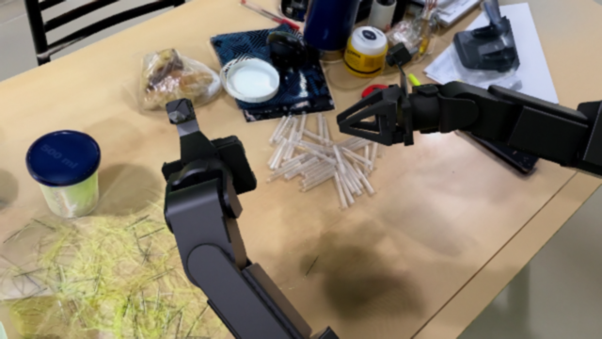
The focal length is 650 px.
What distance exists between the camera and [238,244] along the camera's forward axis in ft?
2.342

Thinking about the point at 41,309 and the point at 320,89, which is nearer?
the point at 41,309

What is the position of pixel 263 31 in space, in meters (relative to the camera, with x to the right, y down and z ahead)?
(-0.076, -0.282, 1.333)

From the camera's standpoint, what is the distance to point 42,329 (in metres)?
0.883

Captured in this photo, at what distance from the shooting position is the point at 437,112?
946 millimetres

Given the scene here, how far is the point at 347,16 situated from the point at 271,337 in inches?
29.27

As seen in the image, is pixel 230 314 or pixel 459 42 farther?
pixel 459 42

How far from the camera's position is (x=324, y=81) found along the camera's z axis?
4.151ft

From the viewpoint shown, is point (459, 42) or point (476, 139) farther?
point (459, 42)

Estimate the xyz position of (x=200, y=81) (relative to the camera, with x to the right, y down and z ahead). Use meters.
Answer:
(-0.183, -0.161, 1.190)

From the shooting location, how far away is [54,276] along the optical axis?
93.5 centimetres

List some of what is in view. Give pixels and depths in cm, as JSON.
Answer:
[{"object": "black block", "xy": [480, 57], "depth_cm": 132.3}, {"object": "shallow white disc", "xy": [257, 82], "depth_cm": 123.4}]

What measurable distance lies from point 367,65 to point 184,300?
0.601 metres

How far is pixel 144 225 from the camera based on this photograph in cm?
100.9

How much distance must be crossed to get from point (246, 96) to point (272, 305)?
1.923 feet

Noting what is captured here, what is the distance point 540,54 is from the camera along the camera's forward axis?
142.0cm

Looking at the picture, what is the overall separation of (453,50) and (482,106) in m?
0.462

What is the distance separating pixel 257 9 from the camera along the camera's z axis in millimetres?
1386
